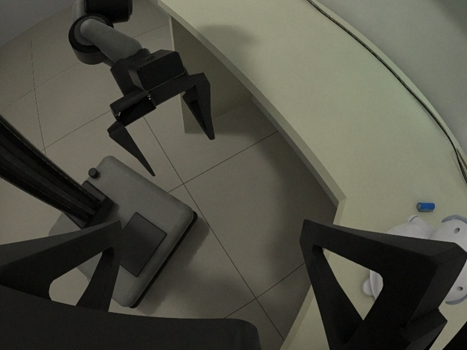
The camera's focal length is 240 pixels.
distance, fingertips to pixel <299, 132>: 32 centimeters.
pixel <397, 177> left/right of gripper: Right.
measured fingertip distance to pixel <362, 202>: 33 centimeters.
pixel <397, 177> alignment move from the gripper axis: 36 centimeters to the right, 6 centimeters down.
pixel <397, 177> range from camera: 35 centimeters.
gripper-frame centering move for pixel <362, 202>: 25 centimeters to the right, 9 centimeters down.
